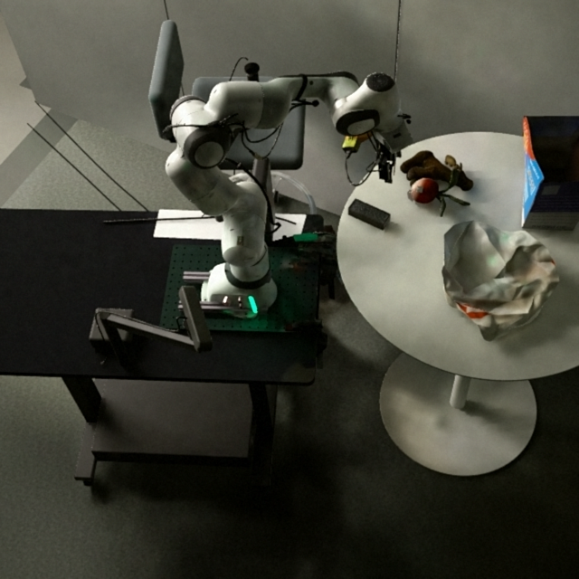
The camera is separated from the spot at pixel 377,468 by 3.38 m.
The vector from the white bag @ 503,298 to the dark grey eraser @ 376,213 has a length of 0.47 m.
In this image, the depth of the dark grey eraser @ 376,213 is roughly 2.66 m.
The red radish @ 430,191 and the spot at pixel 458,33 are 0.64 m apart.
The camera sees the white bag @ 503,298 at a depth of 2.46 m.
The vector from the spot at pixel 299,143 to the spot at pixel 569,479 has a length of 1.61 m.
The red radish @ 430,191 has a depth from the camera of 2.65 m.
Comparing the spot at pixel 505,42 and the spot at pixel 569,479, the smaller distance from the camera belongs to the spot at pixel 505,42.
